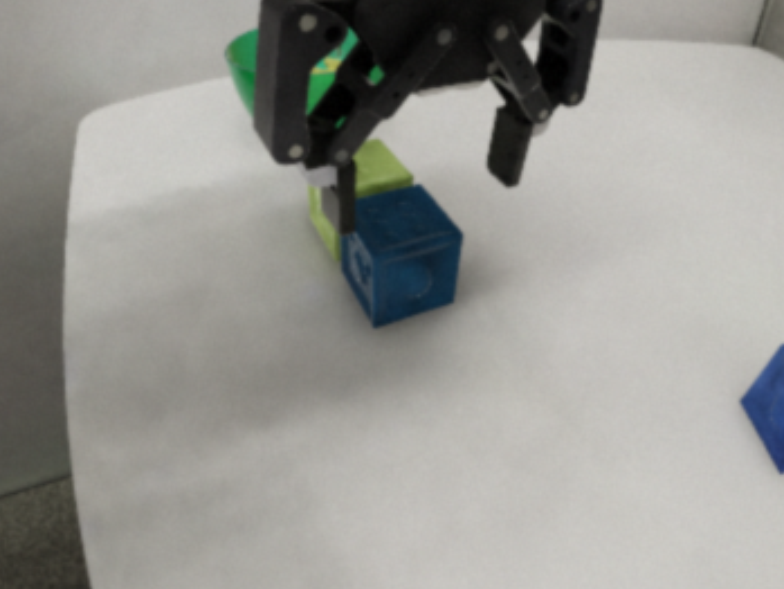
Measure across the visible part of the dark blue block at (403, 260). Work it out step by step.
Actual span ≈ 7.6 cm
Edges: (383, 191), (420, 314)
Apparent span = √((420 − 383)² + (314 − 191)²) = 128 px
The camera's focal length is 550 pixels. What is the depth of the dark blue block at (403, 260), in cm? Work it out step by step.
Depth = focal length × actual span / apparent span = 550 × 7.6 / 128 = 32.7 cm
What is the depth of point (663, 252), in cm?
39.8
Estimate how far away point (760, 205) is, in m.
0.473
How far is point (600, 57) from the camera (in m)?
0.711
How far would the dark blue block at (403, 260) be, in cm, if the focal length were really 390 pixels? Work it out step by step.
Depth = focal length × actual span / apparent span = 390 × 7.6 / 128 = 23.2 cm
